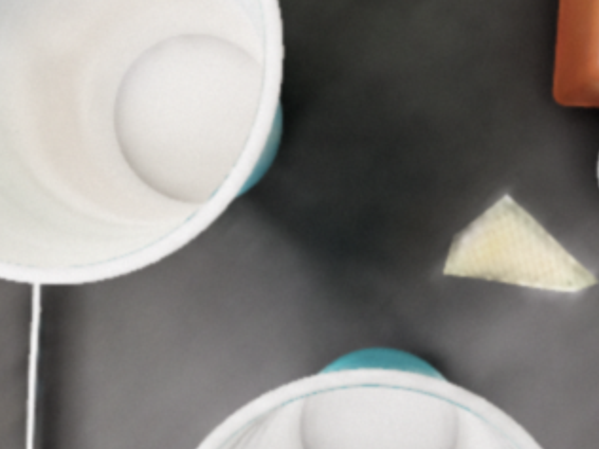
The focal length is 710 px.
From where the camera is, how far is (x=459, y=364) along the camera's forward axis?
0.848 feet

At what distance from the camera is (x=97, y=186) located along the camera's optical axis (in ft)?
0.777

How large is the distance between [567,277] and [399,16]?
114 millimetres

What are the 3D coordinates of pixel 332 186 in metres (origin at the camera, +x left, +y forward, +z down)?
(-0.013, 0.264, -0.014)

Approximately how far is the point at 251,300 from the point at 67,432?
3.45 inches

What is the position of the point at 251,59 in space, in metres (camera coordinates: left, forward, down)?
(0.016, 0.265, -0.058)

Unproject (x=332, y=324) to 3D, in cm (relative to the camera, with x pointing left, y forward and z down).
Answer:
(-1.3, 26.5, 3.8)

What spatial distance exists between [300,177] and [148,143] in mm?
56

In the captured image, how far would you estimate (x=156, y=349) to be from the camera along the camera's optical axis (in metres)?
0.274

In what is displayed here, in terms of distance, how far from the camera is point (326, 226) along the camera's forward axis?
0.264 metres

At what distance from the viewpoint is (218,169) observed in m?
0.267

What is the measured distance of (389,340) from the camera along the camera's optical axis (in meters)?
0.262

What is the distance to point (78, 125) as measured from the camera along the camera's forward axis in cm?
24.8

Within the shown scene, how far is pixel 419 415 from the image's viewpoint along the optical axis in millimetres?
259

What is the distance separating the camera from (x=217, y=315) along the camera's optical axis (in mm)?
270

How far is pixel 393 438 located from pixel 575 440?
0.070 m

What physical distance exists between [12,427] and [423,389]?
7.74 inches
